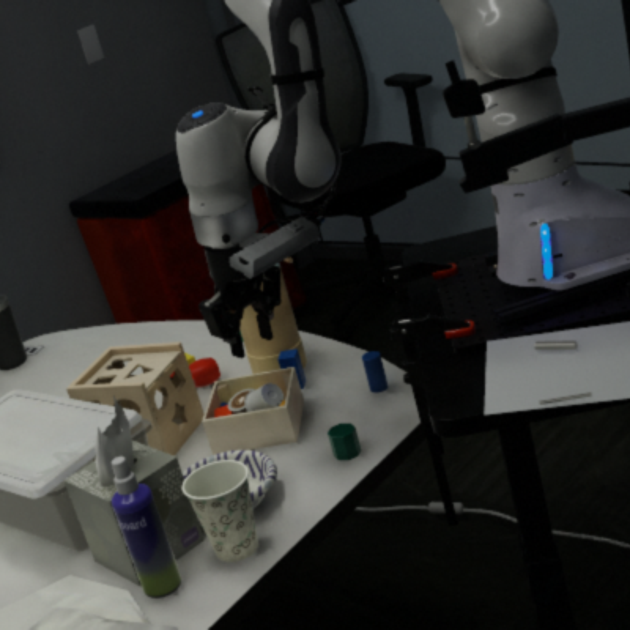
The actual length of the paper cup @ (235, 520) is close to 0.13 meters.
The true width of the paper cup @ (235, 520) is 0.07 meters.
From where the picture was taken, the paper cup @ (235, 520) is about 1.38 meters away.
